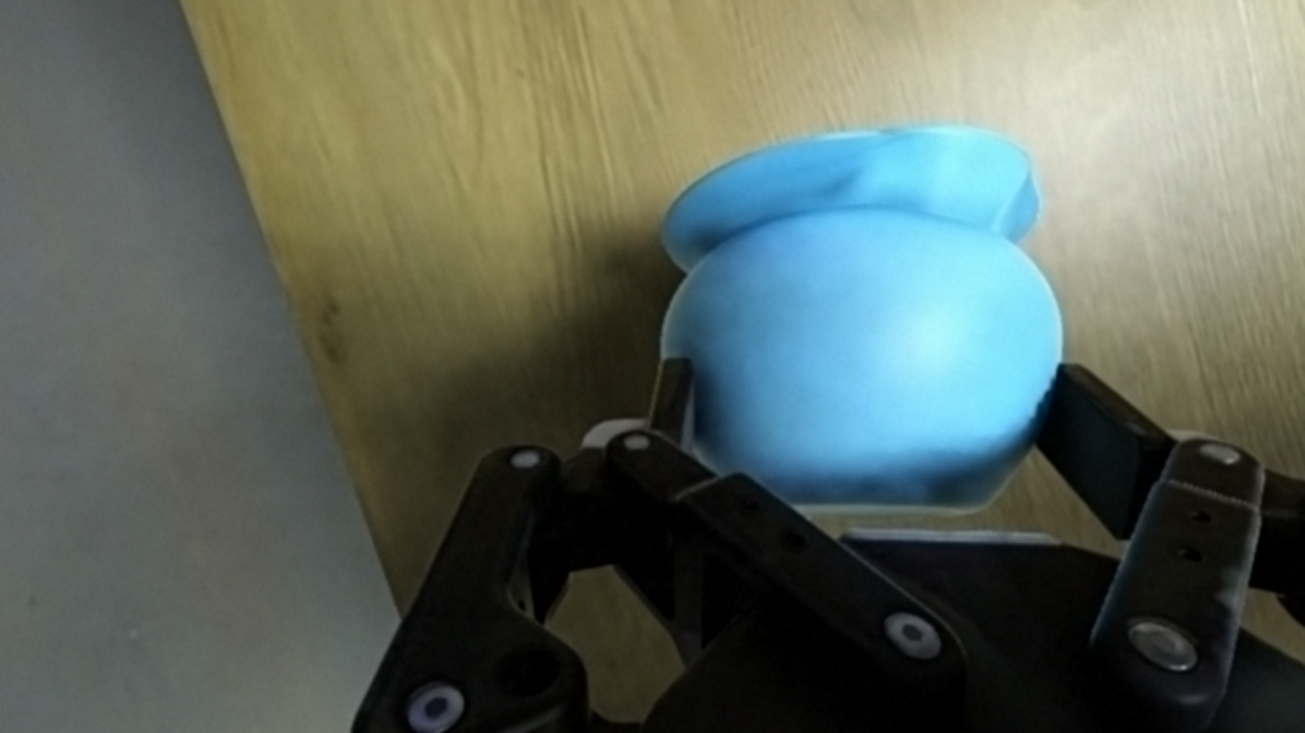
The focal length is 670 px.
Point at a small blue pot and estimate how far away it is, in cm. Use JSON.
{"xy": [933, 373], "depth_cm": 13.1}
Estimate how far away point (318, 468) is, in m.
0.79
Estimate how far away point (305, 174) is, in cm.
26.2
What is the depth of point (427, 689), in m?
0.07
